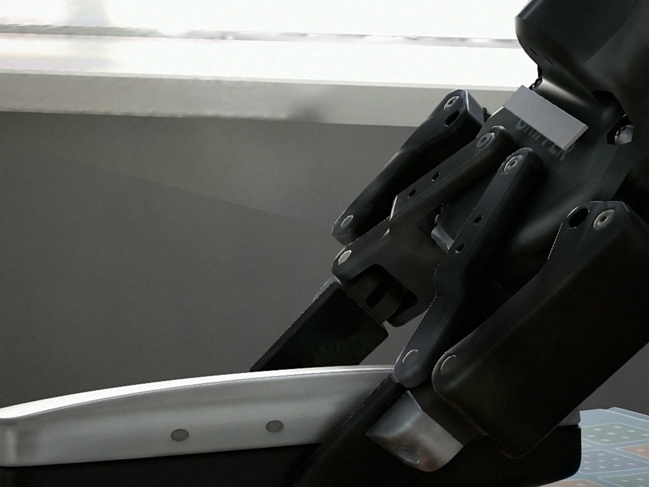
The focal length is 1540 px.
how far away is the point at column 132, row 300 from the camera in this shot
219 cm.
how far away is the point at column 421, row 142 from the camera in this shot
46 cm.
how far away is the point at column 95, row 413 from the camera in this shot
37 cm.
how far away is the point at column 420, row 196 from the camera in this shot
42 cm.
